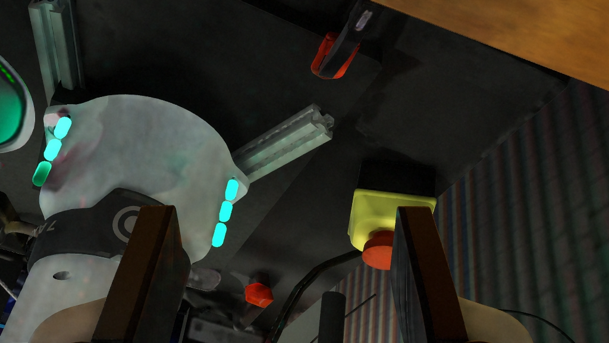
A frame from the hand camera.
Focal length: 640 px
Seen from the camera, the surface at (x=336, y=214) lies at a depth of 722 mm.
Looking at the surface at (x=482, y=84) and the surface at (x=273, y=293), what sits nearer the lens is the surface at (x=482, y=84).
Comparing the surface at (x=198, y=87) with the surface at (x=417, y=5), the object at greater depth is the surface at (x=198, y=87).
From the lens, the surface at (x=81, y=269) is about 437 mm away.
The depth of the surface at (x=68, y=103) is 538 mm.
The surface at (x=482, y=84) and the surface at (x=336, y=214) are 247 mm apart.
